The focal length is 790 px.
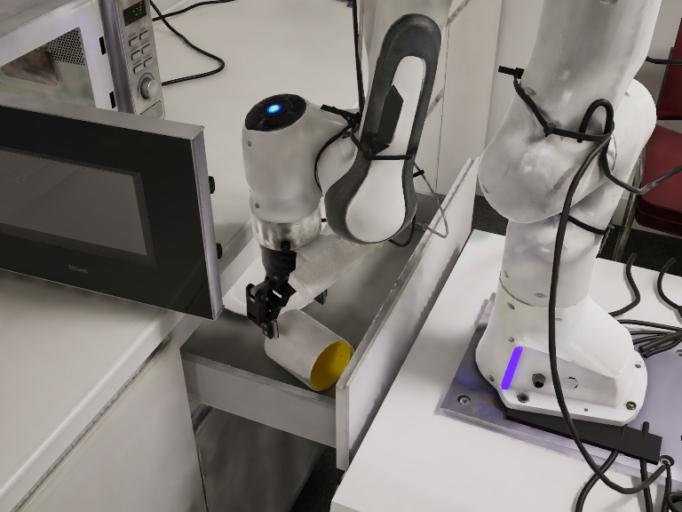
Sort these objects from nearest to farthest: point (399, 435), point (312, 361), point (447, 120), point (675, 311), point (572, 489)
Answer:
1. point (572, 489)
2. point (399, 435)
3. point (312, 361)
4. point (675, 311)
5. point (447, 120)

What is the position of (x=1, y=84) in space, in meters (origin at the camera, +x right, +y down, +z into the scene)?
(-0.546, -0.276, 1.271)

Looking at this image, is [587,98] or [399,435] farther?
[399,435]

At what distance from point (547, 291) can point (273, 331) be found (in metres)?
0.37

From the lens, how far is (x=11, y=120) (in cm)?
85.3

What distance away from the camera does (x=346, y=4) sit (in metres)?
1.84

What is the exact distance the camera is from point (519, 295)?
0.96m

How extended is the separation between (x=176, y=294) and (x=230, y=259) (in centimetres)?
17.4

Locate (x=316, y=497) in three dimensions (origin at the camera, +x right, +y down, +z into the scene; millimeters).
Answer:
(-56, 553, 1815)

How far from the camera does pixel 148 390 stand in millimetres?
977

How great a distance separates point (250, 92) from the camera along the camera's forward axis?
57.31 inches

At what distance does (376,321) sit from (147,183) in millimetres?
365

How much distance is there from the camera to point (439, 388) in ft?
3.50

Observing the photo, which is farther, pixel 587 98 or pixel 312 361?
pixel 312 361

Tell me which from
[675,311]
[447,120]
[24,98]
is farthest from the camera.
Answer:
[447,120]

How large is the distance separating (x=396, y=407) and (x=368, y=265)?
36.9 centimetres

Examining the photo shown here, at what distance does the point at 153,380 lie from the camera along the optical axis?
981 millimetres

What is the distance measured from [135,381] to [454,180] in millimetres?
1586

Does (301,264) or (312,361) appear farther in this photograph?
(312,361)

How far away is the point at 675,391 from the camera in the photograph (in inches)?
40.91

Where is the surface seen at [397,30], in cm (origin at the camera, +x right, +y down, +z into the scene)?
(5.3, -21.3, 74.7)

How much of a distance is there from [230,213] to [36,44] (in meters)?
0.34

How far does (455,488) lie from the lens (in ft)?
3.08
